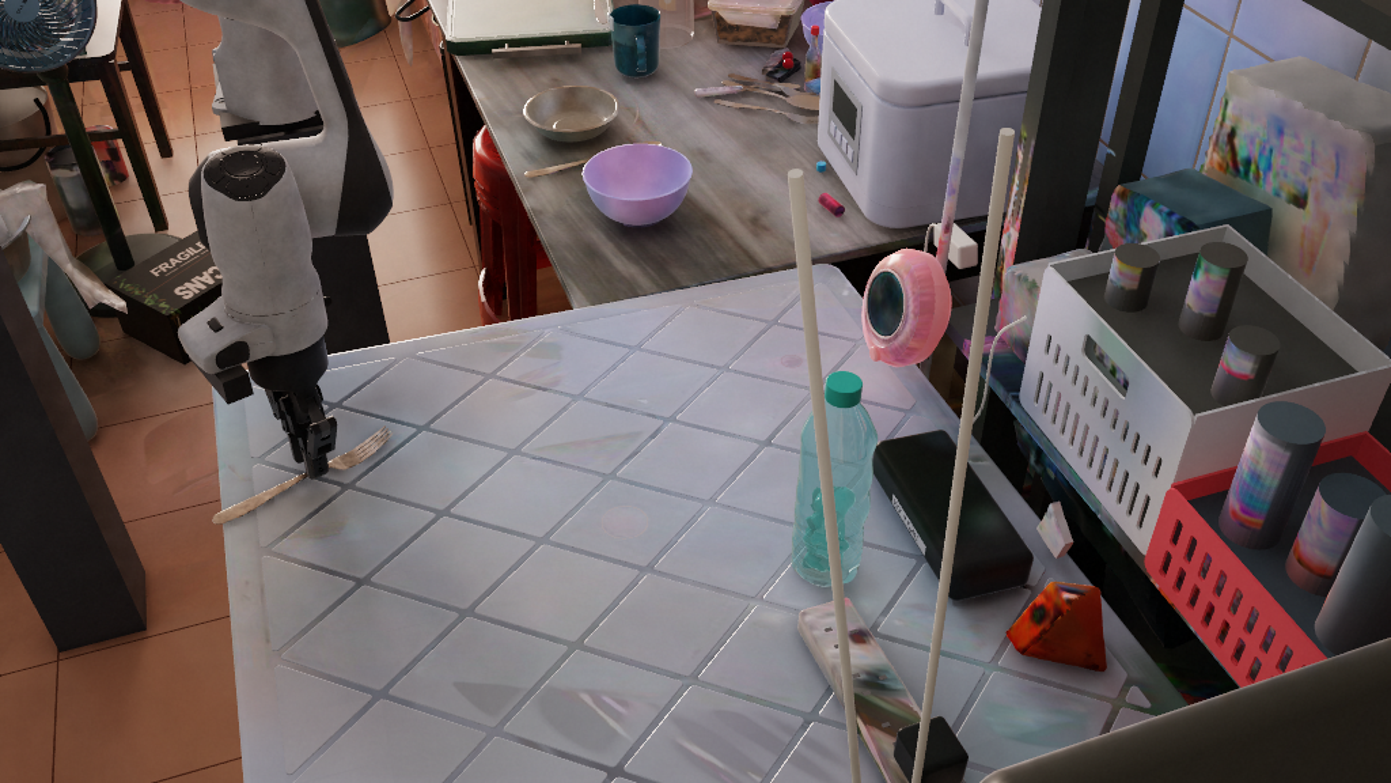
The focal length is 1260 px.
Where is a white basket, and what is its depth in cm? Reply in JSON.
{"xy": [1103, 359], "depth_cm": 115.2}
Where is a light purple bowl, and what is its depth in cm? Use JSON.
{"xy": [651, 190], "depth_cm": 176.9}
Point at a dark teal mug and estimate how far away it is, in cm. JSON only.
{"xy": [639, 59], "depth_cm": 199.4}
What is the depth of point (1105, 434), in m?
1.155
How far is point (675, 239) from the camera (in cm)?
169.5
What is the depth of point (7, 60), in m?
2.411
